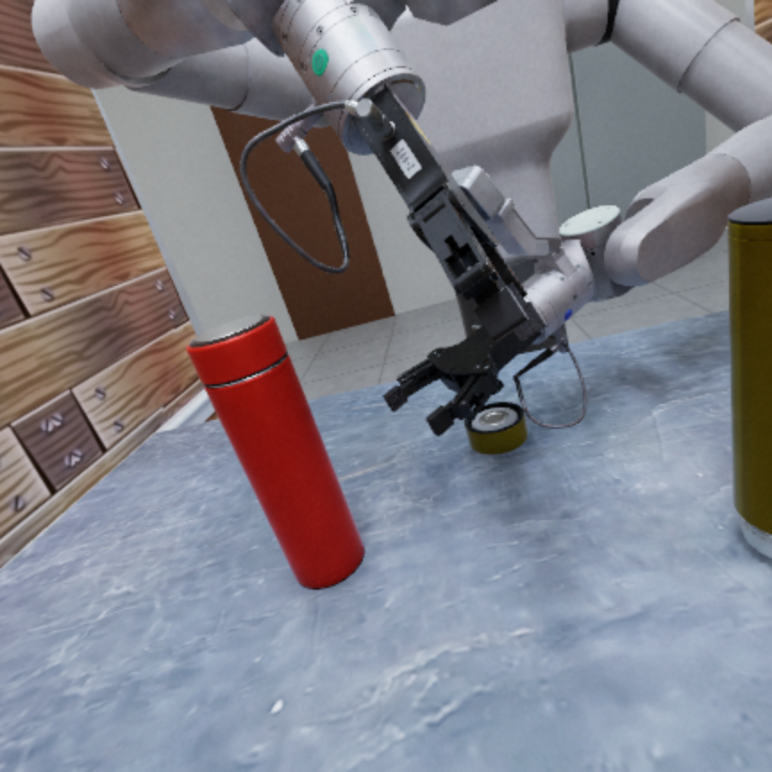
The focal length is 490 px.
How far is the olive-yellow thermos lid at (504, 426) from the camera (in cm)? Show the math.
Actual span: about 6.4 cm
Opposite edges: (466, 434), (526, 422)
Span in pixels = sqrt((526 - 466)^2 + (434 - 422)^2) = 61 px
Distance = focal length * actual span / span in pixels = 490 * 6.4 / 61 = 51.4 cm
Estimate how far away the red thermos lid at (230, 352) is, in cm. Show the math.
Actual span: about 6.2 cm
Opposite edges: (195, 367), (280, 333)
Span in pixels = sqrt((280 - 195)^2 + (367 - 333)^2) = 92 px
Distance = focal length * actual span / span in pixels = 490 * 6.2 / 92 = 33.0 cm
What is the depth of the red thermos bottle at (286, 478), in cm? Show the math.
Actual span: about 6.3 cm
Opposite edges: (253, 492), (330, 461)
Span in pixels = sqrt((330 - 253)^2 + (492 - 461)^2) = 83 px
Distance = focal length * actual span / span in pixels = 490 * 6.3 / 83 = 37.2 cm
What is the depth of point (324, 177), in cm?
29.5
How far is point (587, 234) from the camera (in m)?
0.47
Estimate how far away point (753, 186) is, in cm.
50.5
